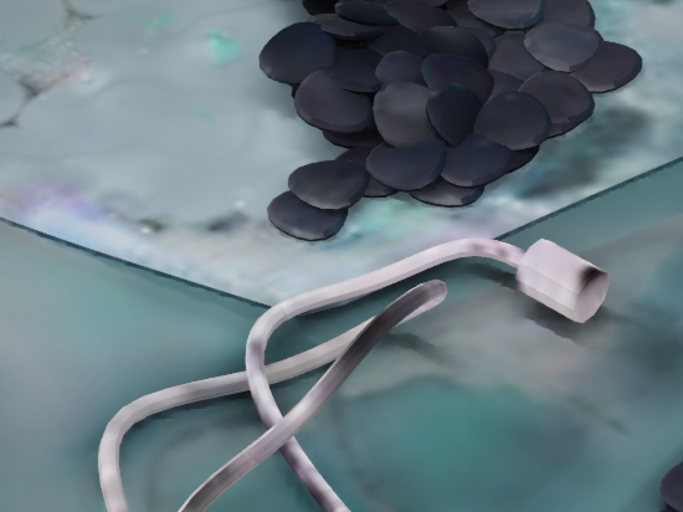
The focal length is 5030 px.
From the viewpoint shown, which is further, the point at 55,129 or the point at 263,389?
the point at 55,129

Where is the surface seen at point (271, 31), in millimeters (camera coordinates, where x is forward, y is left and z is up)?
(1280, 18, 57)

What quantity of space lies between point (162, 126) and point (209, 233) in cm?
4.2

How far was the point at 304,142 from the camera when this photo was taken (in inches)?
49.14

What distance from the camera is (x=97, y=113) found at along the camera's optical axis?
1.260m

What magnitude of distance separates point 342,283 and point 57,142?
94 millimetres

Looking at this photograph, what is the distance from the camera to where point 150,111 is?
126.0cm

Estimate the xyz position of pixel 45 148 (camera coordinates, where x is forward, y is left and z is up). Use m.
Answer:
(1.251, 0.074, 0.027)

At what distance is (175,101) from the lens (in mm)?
1262

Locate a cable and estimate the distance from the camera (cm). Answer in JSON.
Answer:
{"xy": [401, 307], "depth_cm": 113.6}

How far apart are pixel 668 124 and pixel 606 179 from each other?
2.5cm

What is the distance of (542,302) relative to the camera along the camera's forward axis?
119.4 centimetres

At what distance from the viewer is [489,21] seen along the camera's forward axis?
1.272m

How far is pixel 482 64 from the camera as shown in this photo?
126.0 centimetres

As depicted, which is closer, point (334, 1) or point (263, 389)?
point (263, 389)

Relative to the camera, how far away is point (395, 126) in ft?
4.060

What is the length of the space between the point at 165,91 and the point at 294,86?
3.4 cm
